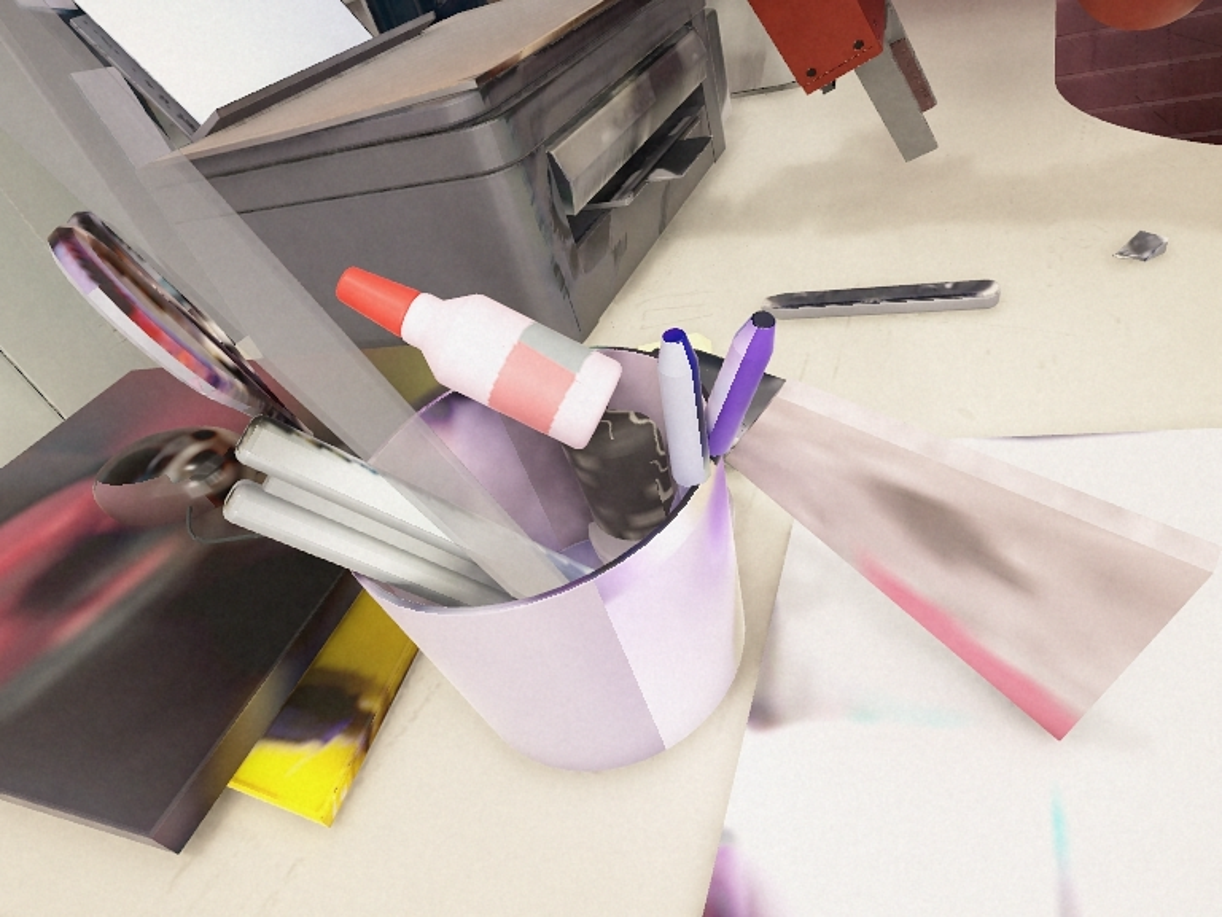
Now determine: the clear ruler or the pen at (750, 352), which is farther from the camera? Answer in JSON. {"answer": "pen"}
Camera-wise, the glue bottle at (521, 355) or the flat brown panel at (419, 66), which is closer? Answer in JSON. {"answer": "glue bottle"}
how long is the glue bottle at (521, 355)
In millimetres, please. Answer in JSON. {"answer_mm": 71}
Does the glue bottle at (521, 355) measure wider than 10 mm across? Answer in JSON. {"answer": true}
